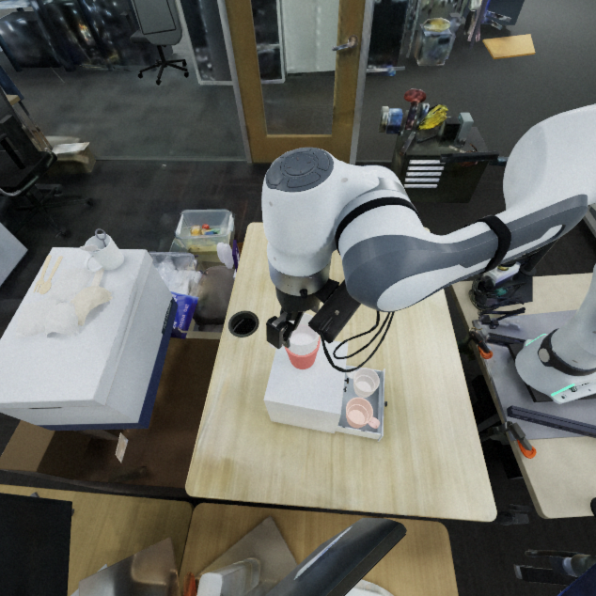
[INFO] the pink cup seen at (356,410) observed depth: 32 inches
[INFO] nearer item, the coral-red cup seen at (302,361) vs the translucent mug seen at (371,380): The coral-red cup
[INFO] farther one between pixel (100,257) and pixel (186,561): Pixel (100,257)
